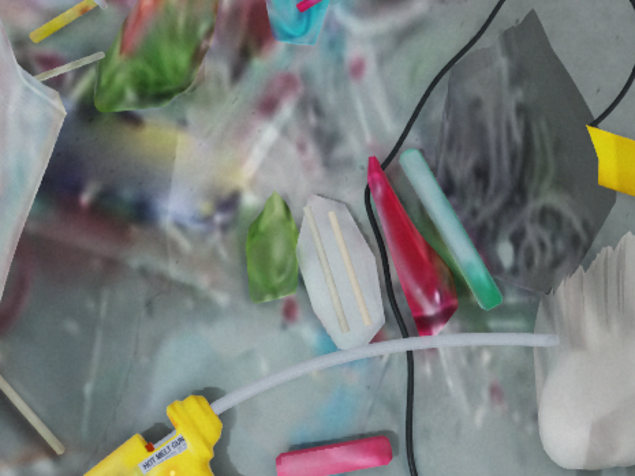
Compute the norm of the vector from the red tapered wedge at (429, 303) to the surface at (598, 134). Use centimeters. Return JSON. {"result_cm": 16.9}
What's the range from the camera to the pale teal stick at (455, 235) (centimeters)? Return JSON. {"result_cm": 40.9}
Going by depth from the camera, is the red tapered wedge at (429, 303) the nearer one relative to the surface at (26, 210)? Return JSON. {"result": false}
